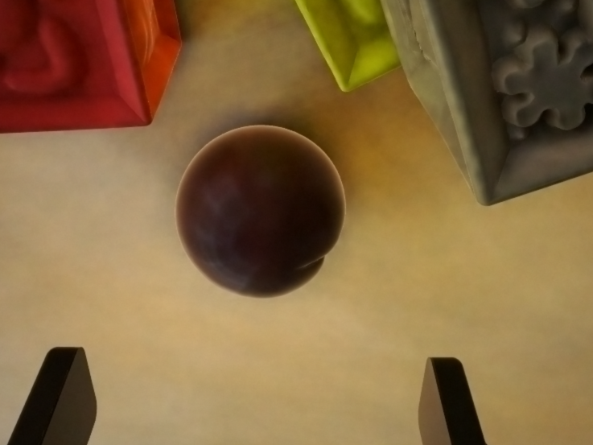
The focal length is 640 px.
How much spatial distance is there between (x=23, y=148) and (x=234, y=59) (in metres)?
0.080

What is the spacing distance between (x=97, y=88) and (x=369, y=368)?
17.7 centimetres

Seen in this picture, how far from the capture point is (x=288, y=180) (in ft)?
0.579

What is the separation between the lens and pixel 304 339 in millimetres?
267

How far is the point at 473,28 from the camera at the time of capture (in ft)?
0.286

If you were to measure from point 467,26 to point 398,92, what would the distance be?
121 millimetres

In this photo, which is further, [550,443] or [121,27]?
[550,443]

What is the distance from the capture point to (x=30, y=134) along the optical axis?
0.700 ft

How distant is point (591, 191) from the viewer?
8.96 inches

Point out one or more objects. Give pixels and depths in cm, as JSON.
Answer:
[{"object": "dark plum", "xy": [253, 231], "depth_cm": 17.4}]

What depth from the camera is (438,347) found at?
0.886 ft

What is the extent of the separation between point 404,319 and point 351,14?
0.151 meters

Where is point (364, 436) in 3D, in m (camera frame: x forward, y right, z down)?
(0.303, 0.033, 0.102)

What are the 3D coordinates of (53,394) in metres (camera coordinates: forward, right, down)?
(0.123, -0.047, 0.033)

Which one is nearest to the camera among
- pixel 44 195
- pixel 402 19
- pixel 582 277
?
pixel 402 19

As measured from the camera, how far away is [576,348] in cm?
27.1

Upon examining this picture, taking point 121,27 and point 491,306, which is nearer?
point 121,27

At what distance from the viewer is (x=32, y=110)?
15.1 cm
